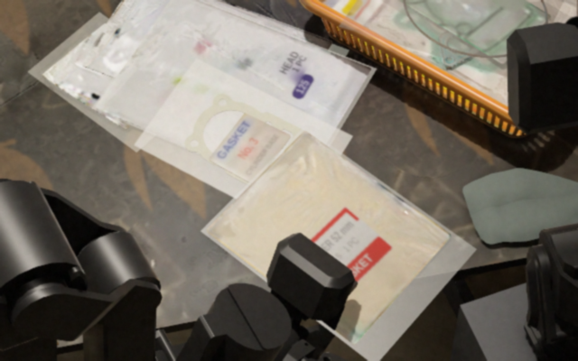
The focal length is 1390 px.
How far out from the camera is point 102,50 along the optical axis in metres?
1.295

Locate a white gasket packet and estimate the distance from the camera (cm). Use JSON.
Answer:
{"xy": [333, 77], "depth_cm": 127.3}

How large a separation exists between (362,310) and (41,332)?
44.8 centimetres

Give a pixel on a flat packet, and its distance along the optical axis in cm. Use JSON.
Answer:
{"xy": [243, 126], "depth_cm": 124.2}

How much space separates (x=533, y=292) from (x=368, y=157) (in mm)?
248

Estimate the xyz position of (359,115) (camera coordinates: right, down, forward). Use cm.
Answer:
(6.4, -5.9, 125.9)

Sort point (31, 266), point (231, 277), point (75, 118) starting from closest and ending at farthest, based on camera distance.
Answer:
point (31, 266) → point (231, 277) → point (75, 118)

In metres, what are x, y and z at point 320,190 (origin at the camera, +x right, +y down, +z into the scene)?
(0.027, 0.009, 1.205)

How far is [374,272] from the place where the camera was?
1164 millimetres

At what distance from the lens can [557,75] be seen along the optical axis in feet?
2.614

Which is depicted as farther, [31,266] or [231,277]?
[231,277]

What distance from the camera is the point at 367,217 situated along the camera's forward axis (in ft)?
3.907

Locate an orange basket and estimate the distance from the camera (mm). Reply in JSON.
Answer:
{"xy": [399, 55], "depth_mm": 1219}

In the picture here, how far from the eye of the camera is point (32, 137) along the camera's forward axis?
49.31 inches

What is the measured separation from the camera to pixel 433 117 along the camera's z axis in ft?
4.122

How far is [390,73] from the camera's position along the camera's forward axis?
4.216 ft

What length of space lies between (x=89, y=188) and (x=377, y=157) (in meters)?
0.256

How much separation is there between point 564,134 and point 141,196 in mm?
382

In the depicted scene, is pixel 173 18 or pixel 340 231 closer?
pixel 340 231

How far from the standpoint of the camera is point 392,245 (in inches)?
46.35
